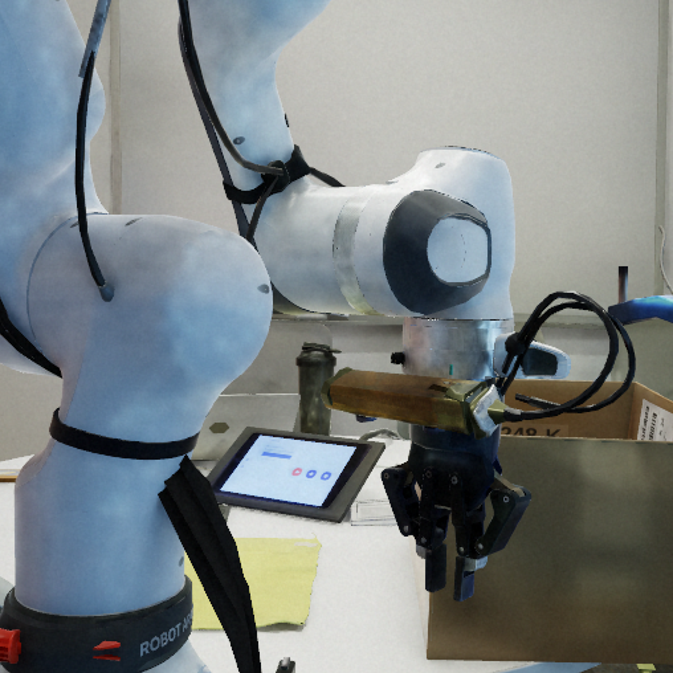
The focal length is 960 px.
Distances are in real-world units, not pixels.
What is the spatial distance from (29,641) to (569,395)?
1088 millimetres

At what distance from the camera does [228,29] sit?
22.97 inches

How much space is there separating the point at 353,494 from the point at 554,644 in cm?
60.7

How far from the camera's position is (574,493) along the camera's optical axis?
3.488 feet

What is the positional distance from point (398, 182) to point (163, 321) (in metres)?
0.24

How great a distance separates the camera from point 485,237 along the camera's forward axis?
697 millimetres

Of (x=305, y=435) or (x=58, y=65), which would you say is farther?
(x=305, y=435)

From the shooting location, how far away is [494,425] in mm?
652

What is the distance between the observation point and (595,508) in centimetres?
106.4

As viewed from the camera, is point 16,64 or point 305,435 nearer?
point 16,64

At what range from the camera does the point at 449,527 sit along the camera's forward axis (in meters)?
1.07

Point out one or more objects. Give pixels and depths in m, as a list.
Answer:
- black tablet (335, 468): 1.708 m

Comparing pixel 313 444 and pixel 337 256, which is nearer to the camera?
pixel 337 256

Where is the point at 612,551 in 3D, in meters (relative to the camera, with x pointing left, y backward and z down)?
(-0.311, -1.068, 0.242)

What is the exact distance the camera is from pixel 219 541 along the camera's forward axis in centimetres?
60.2

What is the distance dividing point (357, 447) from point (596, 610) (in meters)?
0.73

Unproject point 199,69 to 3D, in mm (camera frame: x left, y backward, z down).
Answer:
(78, -551, -153)

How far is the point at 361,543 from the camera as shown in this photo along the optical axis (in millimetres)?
1504
